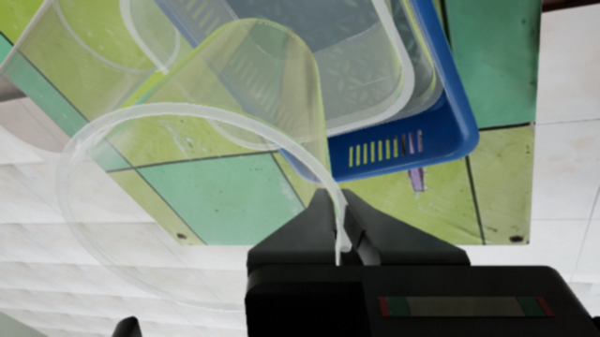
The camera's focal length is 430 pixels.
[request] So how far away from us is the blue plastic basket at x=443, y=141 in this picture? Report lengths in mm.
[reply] Somewhere near 344 millimeters.
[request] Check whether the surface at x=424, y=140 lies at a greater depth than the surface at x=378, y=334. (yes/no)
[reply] Yes.
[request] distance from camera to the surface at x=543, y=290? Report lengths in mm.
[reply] 88 millimeters, roughly.
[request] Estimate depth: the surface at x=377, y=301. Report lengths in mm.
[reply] 85 millimeters from the camera.
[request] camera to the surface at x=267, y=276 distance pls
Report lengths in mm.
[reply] Approximately 92 millimeters.
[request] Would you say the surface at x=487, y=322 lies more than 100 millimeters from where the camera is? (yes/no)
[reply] No.
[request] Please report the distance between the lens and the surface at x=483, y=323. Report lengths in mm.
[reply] The surface at x=483, y=323 sits about 81 millimeters away.
